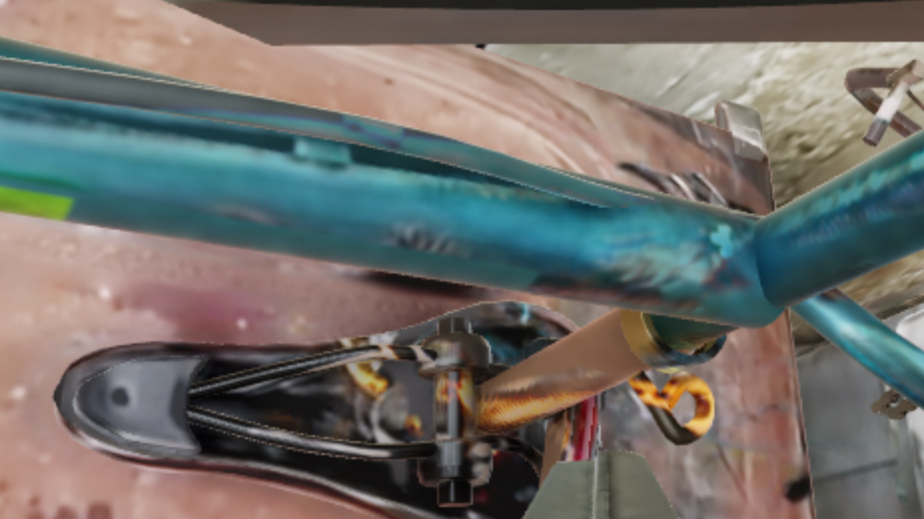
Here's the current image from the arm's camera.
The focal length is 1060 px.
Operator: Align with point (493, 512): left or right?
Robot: left
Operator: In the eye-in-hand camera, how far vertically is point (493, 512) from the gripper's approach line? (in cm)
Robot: 28cm down
